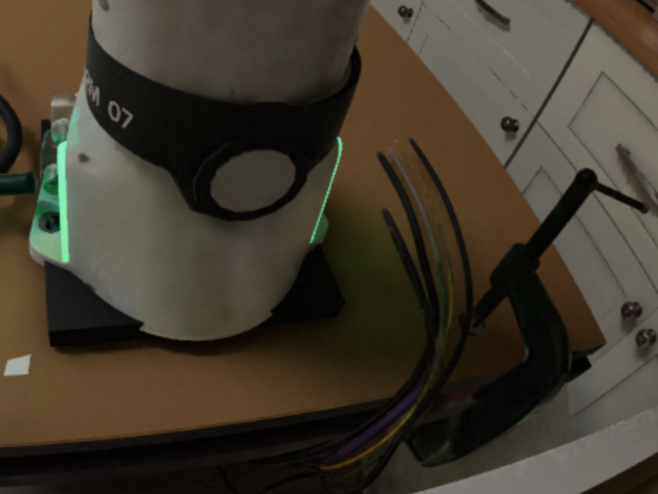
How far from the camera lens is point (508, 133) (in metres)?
1.034

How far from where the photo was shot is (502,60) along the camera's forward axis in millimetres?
1023

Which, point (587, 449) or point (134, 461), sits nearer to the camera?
point (587, 449)

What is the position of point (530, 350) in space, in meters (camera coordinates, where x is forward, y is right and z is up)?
(0.307, 0.127, -0.059)

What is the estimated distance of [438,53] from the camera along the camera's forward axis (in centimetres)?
120.7

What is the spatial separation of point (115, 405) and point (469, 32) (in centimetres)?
110.6

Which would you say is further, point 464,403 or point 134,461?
point 464,403

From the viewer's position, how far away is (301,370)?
0.296m

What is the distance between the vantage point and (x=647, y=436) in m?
0.195

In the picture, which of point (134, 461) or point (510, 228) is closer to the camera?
point (134, 461)

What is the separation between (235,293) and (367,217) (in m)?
0.161

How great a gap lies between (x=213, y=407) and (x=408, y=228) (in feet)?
0.688

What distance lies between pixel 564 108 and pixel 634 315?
0.375m

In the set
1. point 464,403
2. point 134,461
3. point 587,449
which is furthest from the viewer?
point 464,403

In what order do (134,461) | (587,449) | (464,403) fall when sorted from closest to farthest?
(587,449), (134,461), (464,403)

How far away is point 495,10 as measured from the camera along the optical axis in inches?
39.00

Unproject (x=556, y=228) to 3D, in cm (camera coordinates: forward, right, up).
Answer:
(29.2, 13.4, 1.2)

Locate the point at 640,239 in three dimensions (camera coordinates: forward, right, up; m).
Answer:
(0.773, 0.517, 0.019)

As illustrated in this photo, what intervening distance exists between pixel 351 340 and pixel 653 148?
702 millimetres

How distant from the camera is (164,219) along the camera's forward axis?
21.9 centimetres

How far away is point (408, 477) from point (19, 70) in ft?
2.112

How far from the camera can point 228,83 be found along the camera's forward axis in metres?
0.170

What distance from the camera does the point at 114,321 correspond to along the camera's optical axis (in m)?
0.253
